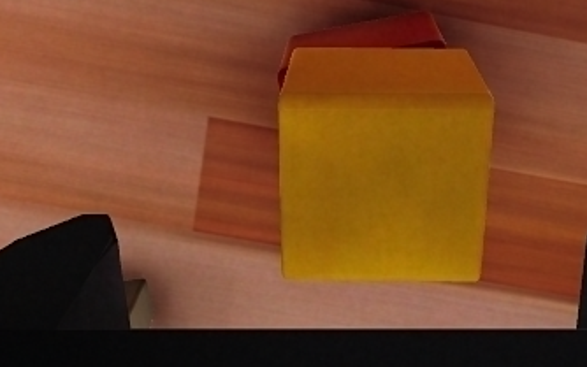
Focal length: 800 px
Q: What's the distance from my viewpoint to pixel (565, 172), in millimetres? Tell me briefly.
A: Maybe 171 mm.
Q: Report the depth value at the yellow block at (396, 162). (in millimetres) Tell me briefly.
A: Roughly 110 mm from the viewpoint.
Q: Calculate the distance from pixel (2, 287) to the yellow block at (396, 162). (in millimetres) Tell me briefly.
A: Best guess: 54 mm.
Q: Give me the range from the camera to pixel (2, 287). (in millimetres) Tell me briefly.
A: Pixel (2, 287) sits about 76 mm away.
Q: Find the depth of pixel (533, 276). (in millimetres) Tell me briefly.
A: It's 182 mm away.
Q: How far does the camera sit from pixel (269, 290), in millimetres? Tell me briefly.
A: It's 188 mm away.
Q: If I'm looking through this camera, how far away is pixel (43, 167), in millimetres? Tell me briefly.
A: Pixel (43, 167) sits about 179 mm away.
